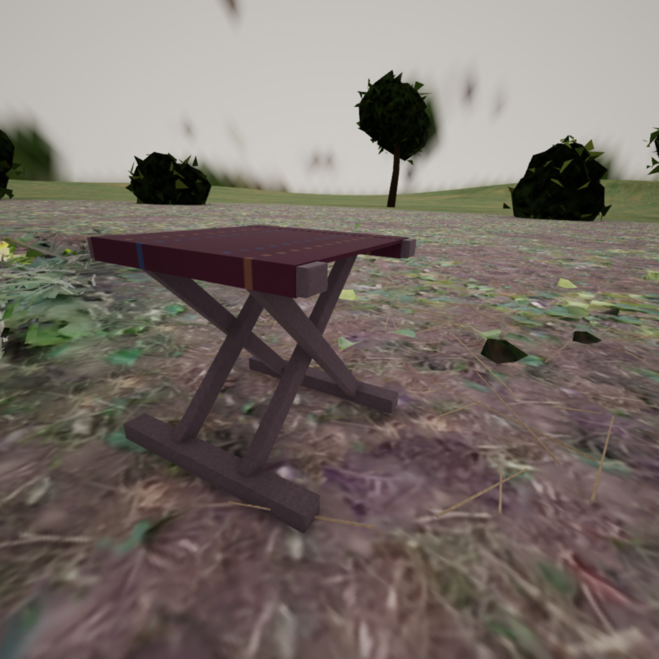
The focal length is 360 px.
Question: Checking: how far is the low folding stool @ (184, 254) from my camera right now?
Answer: 291 millimeters

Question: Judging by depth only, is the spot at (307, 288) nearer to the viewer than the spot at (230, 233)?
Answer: Yes

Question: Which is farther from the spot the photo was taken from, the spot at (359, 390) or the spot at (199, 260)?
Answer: The spot at (359, 390)

